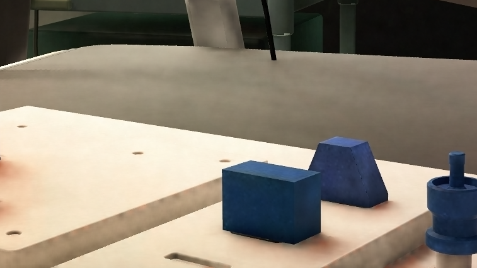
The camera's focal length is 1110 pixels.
The blue block near (348, 159) — depth, in centimeters? Tell me briefly. -> Maybe 30 cm.
Give me the range from the camera to the blue rectangular block near (287, 212). (Unit: centimeters) Answer in a sentence. -> I'd estimate 26 cm.
